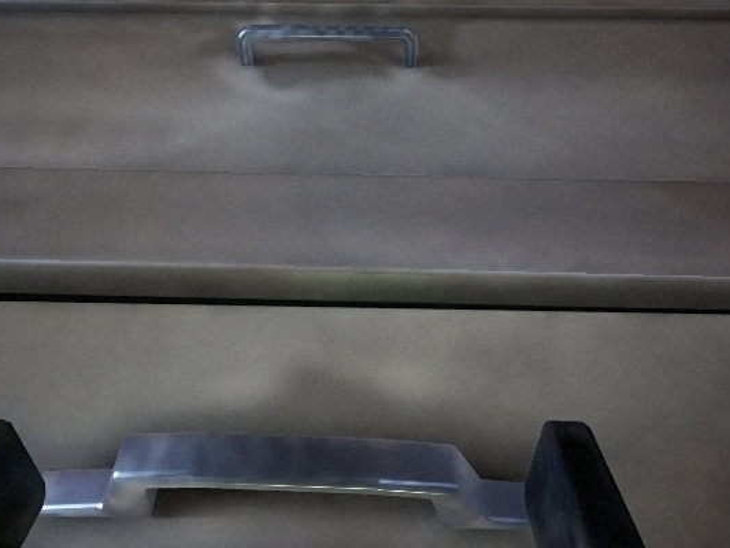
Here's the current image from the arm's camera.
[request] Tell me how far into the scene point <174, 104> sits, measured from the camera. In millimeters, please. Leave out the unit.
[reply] 272
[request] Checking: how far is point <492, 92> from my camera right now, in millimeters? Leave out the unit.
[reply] 285
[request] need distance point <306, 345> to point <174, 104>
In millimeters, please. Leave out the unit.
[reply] 178
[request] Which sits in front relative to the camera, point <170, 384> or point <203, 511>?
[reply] point <203, 511>
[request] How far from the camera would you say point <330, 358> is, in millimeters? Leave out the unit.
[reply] 157
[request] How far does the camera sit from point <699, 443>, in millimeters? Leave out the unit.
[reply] 140
